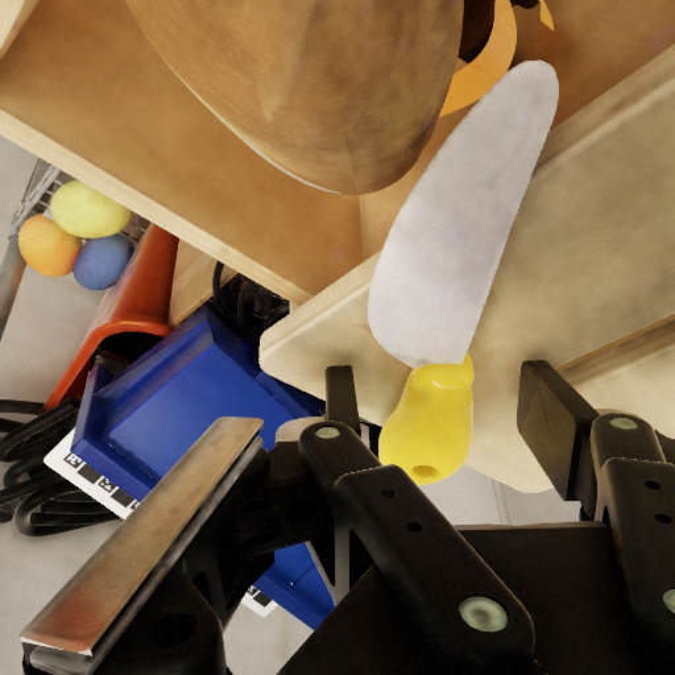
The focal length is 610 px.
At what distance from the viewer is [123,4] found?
0.161m

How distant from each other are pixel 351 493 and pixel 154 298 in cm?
50.8

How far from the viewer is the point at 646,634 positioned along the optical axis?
73 millimetres

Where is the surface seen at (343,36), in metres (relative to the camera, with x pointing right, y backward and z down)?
(0.001, -0.075, -0.037)

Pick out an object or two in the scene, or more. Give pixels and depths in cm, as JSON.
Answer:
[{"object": "orange ball", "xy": [40, 252], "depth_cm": 67.8}, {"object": "toy knife", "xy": [438, 309], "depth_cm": 13.9}]

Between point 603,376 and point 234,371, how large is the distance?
1.066ft

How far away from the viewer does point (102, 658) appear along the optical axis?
0.074 meters

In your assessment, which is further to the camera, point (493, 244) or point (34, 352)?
point (34, 352)

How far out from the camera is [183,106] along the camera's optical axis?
0.520ft

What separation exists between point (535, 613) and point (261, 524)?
5.6 centimetres

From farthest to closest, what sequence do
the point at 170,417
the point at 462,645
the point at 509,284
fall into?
1. the point at 170,417
2. the point at 509,284
3. the point at 462,645

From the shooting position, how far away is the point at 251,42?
76 millimetres

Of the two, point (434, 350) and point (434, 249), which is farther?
point (434, 350)

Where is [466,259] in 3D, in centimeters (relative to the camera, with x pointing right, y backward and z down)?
(2.7, -12.7, -1.6)

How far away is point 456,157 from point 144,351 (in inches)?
23.27

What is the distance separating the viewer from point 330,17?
7.2 cm

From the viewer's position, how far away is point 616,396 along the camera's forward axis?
18.8 cm

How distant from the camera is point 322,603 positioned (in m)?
0.557
